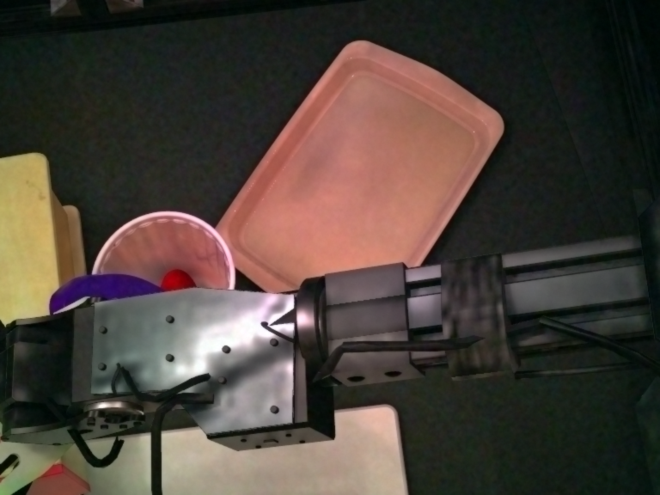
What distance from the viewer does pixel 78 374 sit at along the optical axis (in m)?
0.516

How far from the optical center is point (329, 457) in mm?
854

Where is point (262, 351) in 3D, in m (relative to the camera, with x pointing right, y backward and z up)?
(-0.028, -0.487, -0.043)

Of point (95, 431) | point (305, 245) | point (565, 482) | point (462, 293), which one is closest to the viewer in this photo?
point (462, 293)

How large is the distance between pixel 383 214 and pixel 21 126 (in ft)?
0.993

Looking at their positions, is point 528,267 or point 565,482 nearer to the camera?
point 528,267

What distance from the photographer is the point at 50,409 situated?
0.552m

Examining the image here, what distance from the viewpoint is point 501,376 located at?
880 mm

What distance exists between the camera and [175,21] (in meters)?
0.988

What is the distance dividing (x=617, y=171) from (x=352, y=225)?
0.707ft

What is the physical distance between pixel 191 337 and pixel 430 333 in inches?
4.00

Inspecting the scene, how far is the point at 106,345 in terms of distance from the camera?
20.18 inches

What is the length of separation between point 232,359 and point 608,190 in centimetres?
52.0

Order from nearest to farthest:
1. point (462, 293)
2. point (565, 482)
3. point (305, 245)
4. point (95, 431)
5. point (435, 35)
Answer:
point (462, 293) < point (95, 431) < point (565, 482) < point (305, 245) < point (435, 35)

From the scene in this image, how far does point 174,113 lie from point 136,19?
0.092 m

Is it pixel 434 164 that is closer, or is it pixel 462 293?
pixel 462 293

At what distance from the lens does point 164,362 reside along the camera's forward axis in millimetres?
500

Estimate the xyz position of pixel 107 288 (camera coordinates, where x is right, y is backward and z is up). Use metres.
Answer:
(-0.146, -0.777, -0.027)

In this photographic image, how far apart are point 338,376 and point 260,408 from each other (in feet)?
0.114

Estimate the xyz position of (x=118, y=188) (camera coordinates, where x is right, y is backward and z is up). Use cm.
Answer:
(-16.8, -93.7, 4.7)

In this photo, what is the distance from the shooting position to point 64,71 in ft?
3.197

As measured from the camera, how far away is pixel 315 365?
1.585ft
